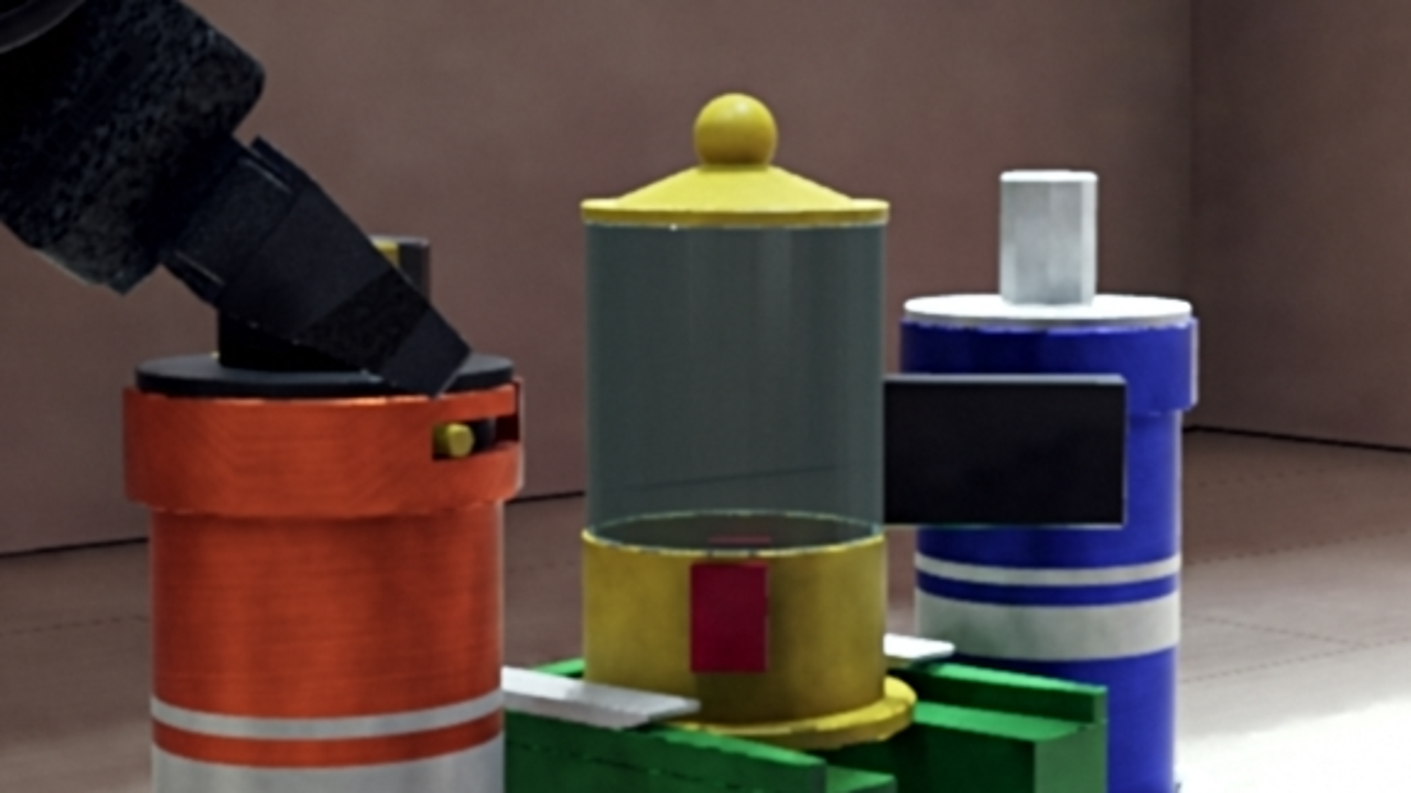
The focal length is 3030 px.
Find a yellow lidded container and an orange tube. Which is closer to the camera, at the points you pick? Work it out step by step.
Yellow lidded container: pixel (698, 300), depth ≈ 69.8 cm
Orange tube: pixel (258, 565), depth ≈ 60.2 cm
Comparison: 60.2 < 69.8
Closer to the camera: orange tube
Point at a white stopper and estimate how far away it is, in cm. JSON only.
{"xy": [1058, 227], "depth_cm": 82.1}
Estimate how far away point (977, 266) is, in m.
1.895
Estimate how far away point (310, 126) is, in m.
1.553
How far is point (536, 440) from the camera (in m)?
1.664
